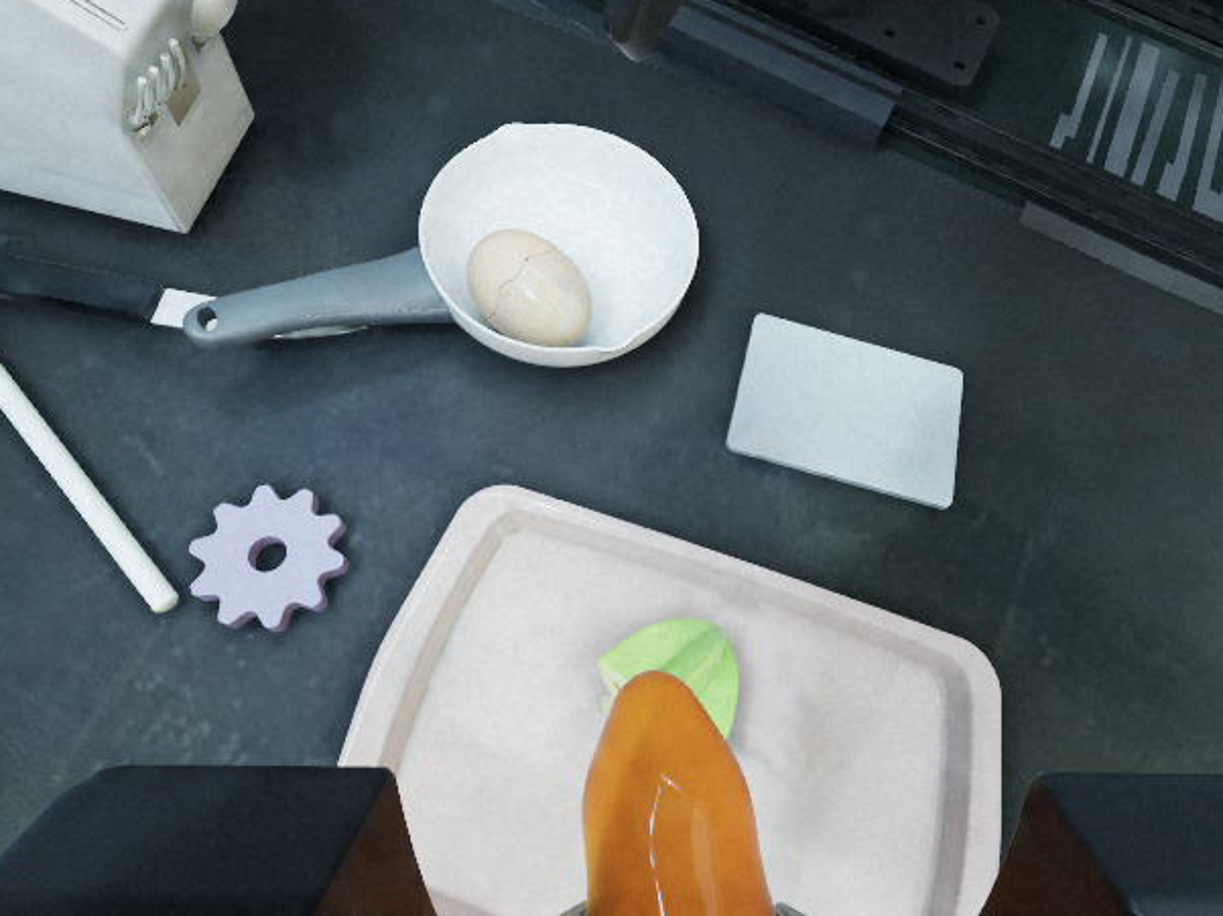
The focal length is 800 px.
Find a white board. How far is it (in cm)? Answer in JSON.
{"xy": [823, 425], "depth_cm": 34.9}
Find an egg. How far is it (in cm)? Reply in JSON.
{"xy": [553, 317], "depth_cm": 31.5}
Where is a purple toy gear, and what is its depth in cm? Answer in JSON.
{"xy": [230, 585], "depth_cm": 28.5}
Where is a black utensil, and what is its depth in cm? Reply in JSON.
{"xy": [157, 307], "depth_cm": 32.7}
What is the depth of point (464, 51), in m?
0.416
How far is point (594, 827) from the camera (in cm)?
12.9
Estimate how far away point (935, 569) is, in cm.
33.3
